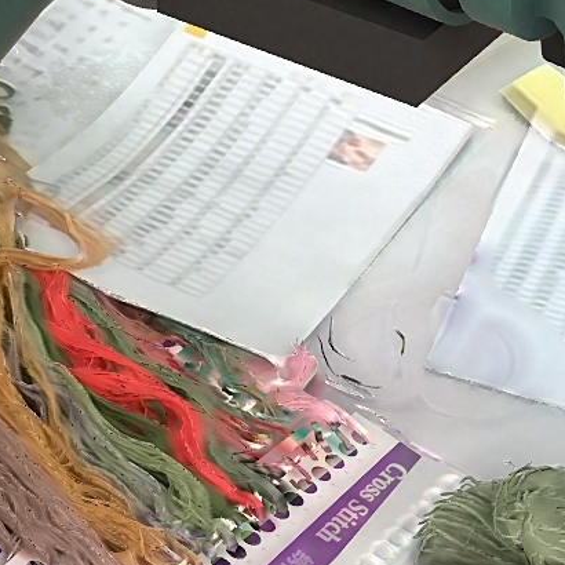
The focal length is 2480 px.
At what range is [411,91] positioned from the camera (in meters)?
0.88

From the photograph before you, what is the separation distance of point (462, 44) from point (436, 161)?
0.68m

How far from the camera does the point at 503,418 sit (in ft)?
4.53

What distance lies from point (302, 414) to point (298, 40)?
0.49 m

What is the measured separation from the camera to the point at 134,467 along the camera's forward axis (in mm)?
1292

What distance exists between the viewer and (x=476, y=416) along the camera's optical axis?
1381 millimetres

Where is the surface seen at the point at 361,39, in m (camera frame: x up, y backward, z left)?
(0.087, -0.883, -0.028)

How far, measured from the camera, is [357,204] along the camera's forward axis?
5.052 feet

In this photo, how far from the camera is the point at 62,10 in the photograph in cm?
166.2

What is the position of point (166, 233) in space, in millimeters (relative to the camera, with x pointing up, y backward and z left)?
(29, -1490, 70)

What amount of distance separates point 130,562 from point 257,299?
0.825 feet

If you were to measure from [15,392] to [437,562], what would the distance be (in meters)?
0.24

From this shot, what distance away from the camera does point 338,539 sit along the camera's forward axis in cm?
129.0

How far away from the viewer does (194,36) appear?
1.64 m

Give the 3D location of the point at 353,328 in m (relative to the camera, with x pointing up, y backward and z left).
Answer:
(-0.027, -1.442, -0.041)

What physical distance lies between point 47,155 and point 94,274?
0.476 feet

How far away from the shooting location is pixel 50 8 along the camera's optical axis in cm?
166.1
